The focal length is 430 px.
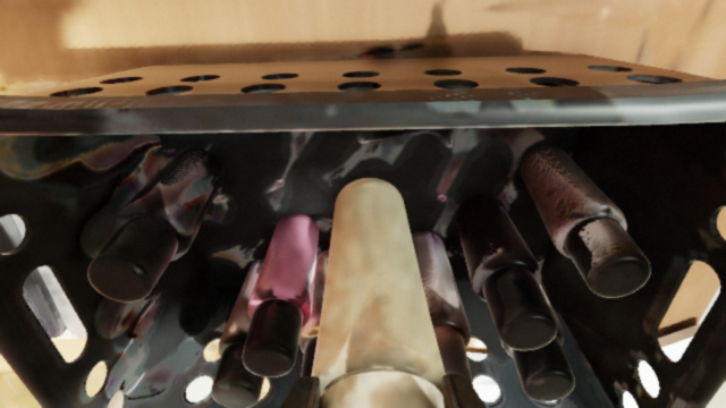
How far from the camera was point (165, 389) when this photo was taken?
22.9cm

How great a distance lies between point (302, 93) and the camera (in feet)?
0.35

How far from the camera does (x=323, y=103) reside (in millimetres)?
101

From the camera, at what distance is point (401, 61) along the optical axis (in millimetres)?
186

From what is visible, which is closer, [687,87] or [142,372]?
[687,87]

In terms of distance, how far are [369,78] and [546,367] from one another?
5.44 inches

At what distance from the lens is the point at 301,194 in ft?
0.77

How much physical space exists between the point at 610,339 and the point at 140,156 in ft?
0.79

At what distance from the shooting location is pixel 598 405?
0.22 metres

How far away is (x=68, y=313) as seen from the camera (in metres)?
0.28

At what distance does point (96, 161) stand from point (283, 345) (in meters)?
0.11

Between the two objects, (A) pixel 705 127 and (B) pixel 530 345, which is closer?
(A) pixel 705 127

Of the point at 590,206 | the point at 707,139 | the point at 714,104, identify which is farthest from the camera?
the point at 590,206

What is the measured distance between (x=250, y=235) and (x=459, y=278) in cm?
13.0

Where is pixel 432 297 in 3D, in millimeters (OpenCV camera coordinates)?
(33, 44, 201)

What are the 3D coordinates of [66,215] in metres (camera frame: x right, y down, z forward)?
(-0.116, 0.005, 0.168)

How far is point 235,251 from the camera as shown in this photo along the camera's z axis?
259mm

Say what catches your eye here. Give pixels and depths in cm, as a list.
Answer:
- cream bottle (363, 237): 11.9 cm
